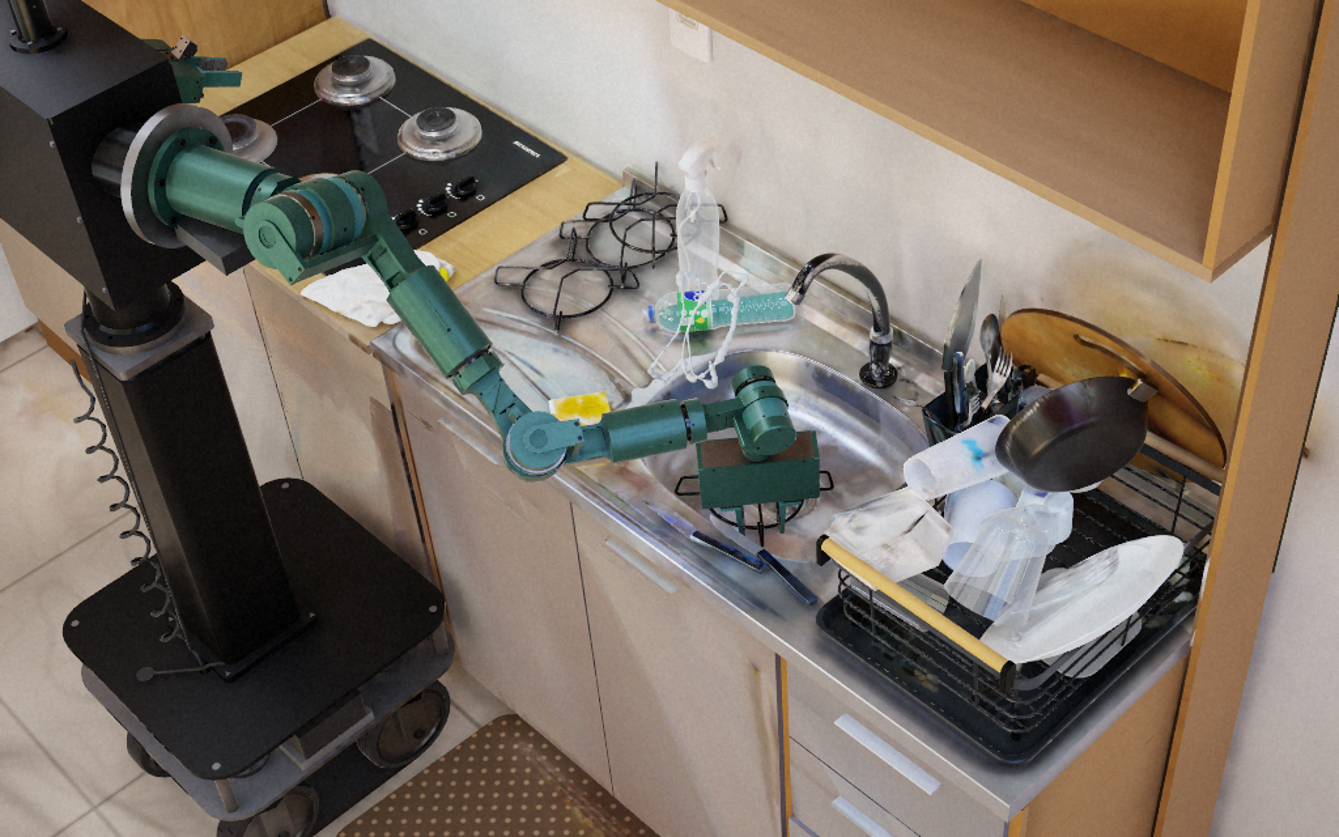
Width-wise, the black frying pan comes in at 0.18 metres.
Along the camera's viewing axis, the black dish drying rack at (1152, 446) is 2.24 metres out.
The estimated width of the clear cups at (995, 573) is 0.08 metres.
